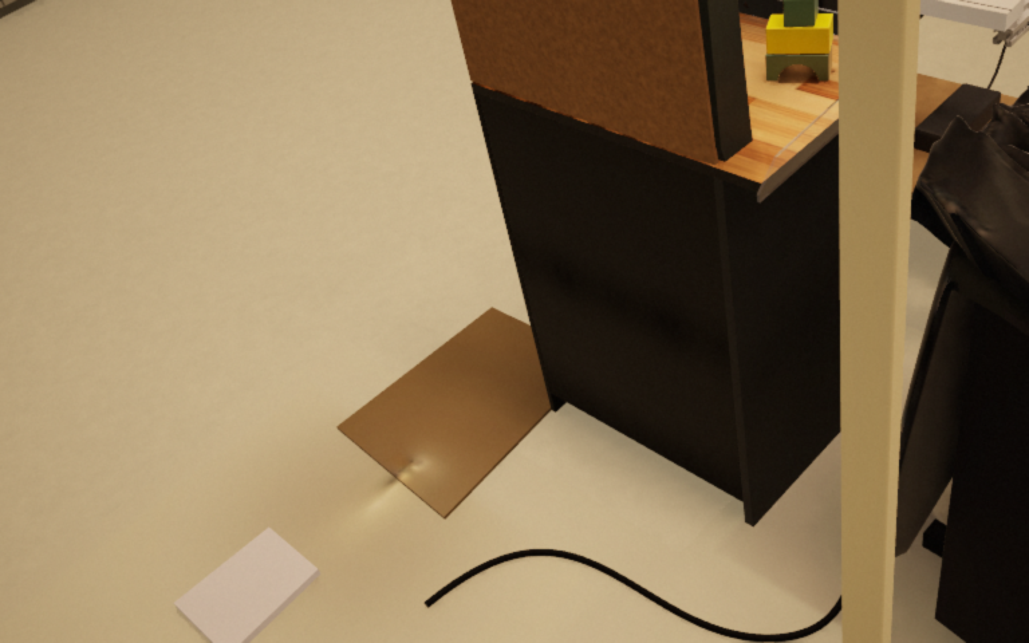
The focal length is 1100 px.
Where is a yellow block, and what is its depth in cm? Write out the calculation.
Location: (787, 40)
Edges: (766, 34), (833, 33)
Apparent size = √((833 − 766)² + (34 − 33)²) = 67 px
True size ≈ 6.2 cm
Distance = focal length × true size ÷ apparent size = 1100 × 6.2 ÷ 67 = 101.8 cm
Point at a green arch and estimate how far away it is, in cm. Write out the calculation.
Location: (823, 71)
Edges: (765, 63), (832, 63)
Apparent size = 832 − 765 = 67 px
True size ≈ 6.4 cm
Distance = focal length × true size ÷ apparent size = 1100 × 6.4 ÷ 67 = 105.1 cm
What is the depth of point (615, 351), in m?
1.348
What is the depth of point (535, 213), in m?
1.292
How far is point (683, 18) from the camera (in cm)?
93.5
